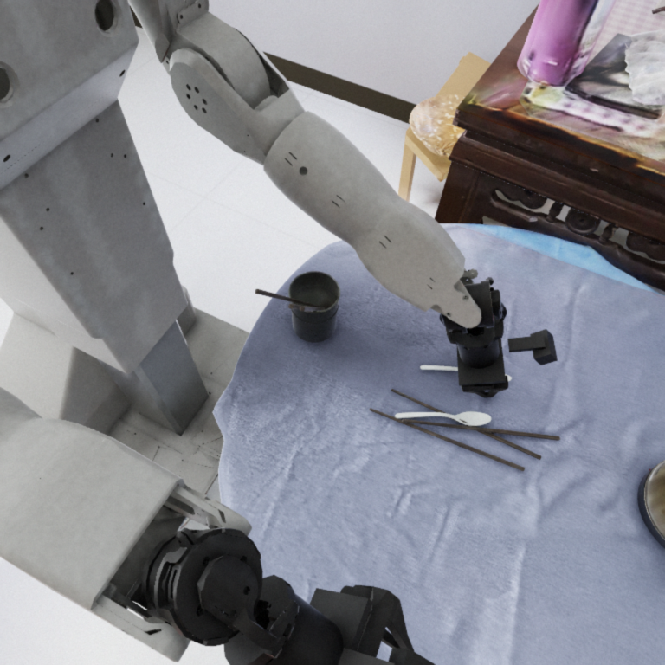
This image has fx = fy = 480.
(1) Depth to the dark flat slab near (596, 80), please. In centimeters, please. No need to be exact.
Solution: 90 cm, roughly.
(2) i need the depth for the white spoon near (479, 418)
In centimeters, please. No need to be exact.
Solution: It's roughly 76 cm from the lens.
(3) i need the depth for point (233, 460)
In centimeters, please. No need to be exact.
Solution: The camera is 72 cm from point (233, 460).
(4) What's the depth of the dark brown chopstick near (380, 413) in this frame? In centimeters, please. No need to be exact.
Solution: Maybe 76 cm.
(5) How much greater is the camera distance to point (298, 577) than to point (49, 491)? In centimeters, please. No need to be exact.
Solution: Point (298, 577) is 33 cm farther back.
